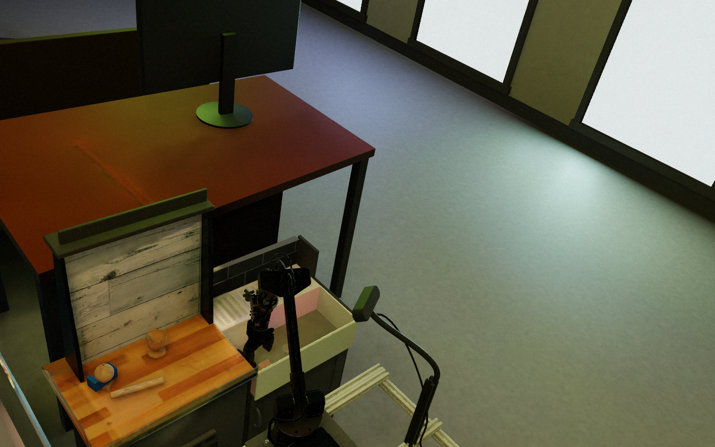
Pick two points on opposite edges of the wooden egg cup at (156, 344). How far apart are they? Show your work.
Real size ≈ 7.2 cm
Endpoints: (156, 328), (156, 358)
Size in the image = 358 − 328 = 30 px
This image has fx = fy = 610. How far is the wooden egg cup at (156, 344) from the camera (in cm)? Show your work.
Depth = focal length × real size ÷ size in the image = 610 × 7.2 ÷ 30 = 146.4 cm
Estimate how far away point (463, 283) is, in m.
2.787
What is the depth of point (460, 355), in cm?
241.2
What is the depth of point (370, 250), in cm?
287.2
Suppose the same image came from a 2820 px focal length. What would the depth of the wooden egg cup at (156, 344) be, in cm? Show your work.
Depth = focal length × real size ÷ size in the image = 2820 × 7.2 ÷ 30 = 676.8 cm
